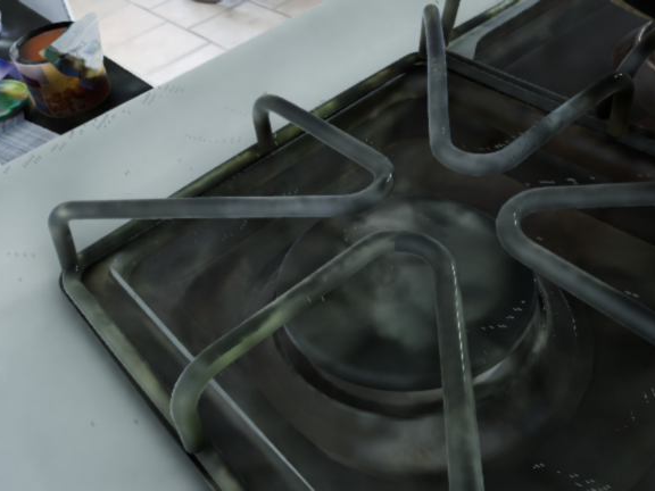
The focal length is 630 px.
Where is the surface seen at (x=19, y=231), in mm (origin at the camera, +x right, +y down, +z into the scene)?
(-134, -6, 265)

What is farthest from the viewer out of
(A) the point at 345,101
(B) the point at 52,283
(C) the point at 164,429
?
(A) the point at 345,101

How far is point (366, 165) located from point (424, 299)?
0.168ft

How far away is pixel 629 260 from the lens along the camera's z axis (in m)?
0.251

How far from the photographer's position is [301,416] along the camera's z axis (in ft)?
0.691

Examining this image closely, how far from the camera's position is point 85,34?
61.3cm

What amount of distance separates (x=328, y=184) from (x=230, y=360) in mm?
149

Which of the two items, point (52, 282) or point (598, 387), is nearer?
point (598, 387)

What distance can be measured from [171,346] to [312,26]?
0.683 feet

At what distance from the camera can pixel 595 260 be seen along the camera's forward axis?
25.3cm

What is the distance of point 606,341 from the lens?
0.227 meters

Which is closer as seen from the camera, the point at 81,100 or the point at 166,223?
the point at 166,223

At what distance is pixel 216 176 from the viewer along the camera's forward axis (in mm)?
275

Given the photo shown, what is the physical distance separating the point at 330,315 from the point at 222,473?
0.200 feet

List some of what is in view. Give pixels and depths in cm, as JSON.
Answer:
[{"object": "grate", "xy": [454, 405], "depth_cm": 15.0}, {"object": "open tin", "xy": [50, 86], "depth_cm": 61.5}]

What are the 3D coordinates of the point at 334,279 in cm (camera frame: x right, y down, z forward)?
(0.2, 1.0, 18.3)

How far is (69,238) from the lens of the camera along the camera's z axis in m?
0.231

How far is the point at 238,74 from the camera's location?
0.323 m
